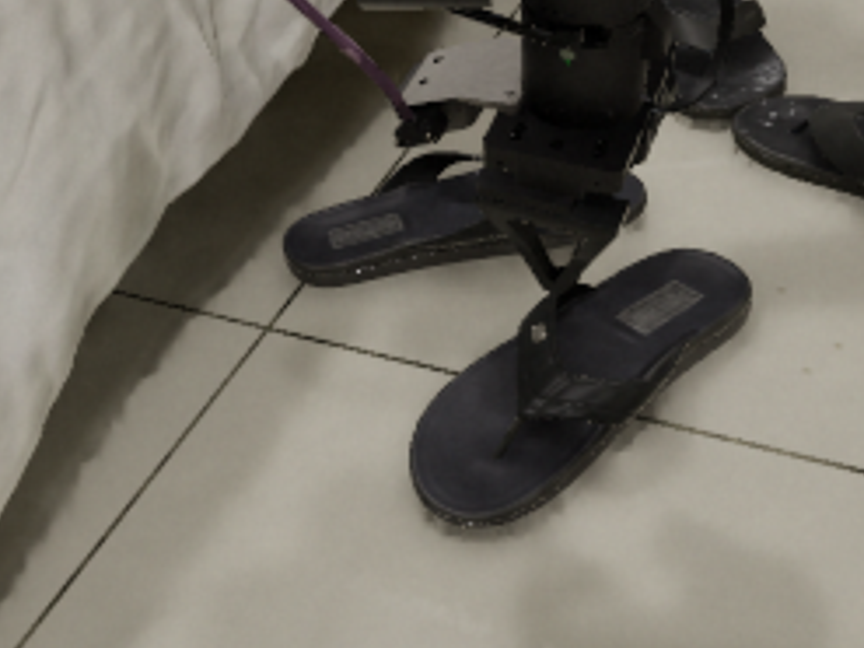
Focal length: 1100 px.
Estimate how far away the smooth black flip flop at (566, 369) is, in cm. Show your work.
Actual span ≈ 9.2 cm
Edges: (521, 320), (622, 430)
Apparent span = √((622 - 521)² + (430 - 320)²) = 149 px
Distance = focal length · actual span / apparent span = 1100 · 9.2 / 149 = 67.9 cm
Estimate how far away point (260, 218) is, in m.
0.937
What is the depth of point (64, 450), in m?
0.745
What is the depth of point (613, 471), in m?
0.651
